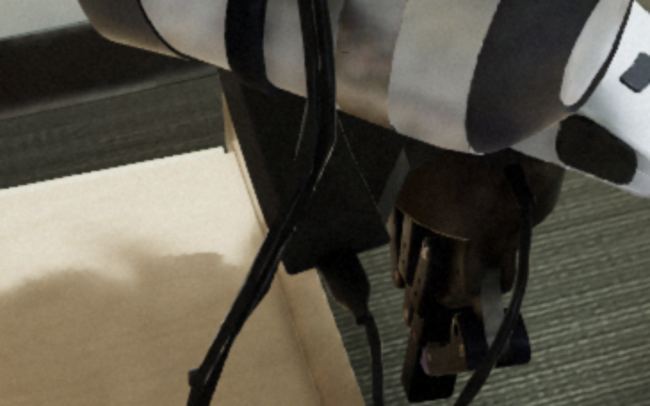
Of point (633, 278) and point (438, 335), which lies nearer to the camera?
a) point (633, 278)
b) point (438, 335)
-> b
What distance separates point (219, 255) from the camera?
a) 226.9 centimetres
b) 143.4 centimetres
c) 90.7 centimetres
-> c
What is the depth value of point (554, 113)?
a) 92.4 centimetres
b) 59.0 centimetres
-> b
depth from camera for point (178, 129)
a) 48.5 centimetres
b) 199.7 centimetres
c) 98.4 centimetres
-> b
